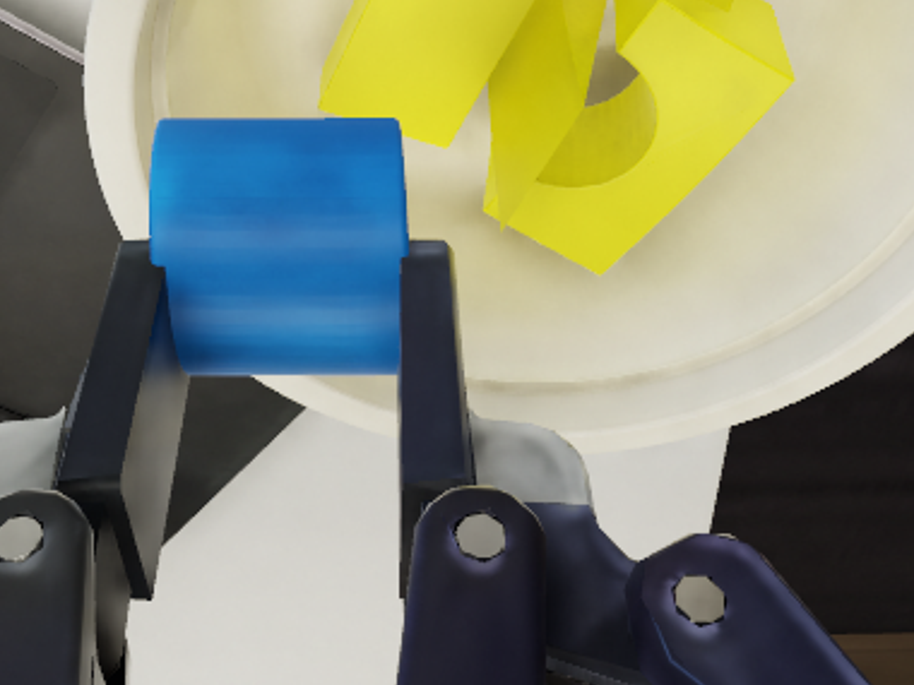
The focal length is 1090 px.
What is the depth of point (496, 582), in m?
0.093
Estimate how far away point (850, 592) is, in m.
1.739
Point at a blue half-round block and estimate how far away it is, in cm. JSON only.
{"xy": [258, 246], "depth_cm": 12.8}
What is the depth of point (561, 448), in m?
0.111
